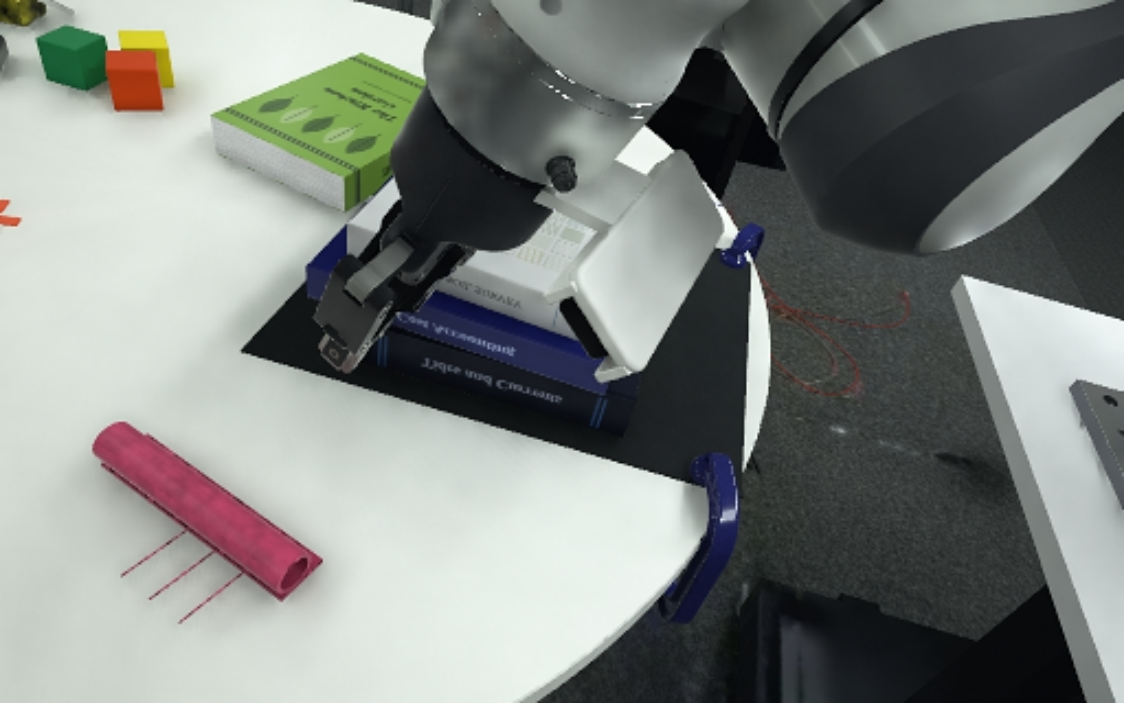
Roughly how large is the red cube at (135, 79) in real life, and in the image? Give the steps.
Real size ≈ 6.8 cm
Endpoints: (135, 51), (135, 112)
Size in pixels = 112 - 51 = 61 px
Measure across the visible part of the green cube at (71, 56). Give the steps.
Real size ≈ 6.7 cm
Endpoints: (63, 85), (79, 29)
Size in pixels = √((79 - 63)² + (85 - 29)²) = 58 px
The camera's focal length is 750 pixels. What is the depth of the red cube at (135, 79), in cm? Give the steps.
Distance from the camera = focal length × real size / size in pixels = 750 × 6.8 / 61 = 83.6 cm
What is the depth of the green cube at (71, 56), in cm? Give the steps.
Distance from the camera = focal length × real size / size in pixels = 750 × 6.7 / 58 = 86.6 cm
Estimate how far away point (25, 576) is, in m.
0.456
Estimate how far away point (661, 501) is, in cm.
59.2
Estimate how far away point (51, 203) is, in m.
0.711
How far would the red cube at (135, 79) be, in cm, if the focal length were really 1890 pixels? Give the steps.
Distance from the camera = focal length × real size / size in pixels = 1890 × 6.8 / 61 = 210.7 cm
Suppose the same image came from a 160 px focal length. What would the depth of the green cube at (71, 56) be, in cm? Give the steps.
Distance from the camera = focal length × real size / size in pixels = 160 × 6.7 / 58 = 18.5 cm
